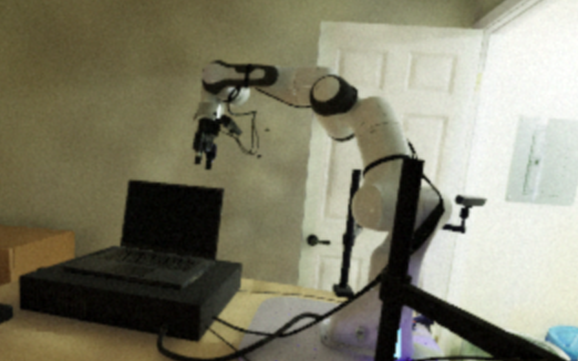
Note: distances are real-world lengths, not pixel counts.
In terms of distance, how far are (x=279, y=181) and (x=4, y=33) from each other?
1.776m

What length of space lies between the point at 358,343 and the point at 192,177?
139.9 cm

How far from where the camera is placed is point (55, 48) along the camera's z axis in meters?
1.766

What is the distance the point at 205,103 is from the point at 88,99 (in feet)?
3.756

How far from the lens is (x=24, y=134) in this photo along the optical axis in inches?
69.52

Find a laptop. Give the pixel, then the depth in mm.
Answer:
[152, 217], 981 mm

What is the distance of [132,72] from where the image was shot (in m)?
1.782

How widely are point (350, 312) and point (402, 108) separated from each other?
1281 mm

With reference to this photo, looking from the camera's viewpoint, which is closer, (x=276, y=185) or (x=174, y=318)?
(x=174, y=318)

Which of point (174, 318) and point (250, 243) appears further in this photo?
point (250, 243)

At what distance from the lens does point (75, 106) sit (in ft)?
5.819

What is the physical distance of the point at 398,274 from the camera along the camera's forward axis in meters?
0.442

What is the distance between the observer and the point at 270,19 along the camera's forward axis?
1802 millimetres

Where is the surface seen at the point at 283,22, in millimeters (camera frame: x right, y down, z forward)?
(-36, -842, 1804)

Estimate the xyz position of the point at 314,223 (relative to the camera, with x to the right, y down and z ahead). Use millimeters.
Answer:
(140, 251, 1694)

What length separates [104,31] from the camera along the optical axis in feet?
5.821

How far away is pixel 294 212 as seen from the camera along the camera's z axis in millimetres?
1821
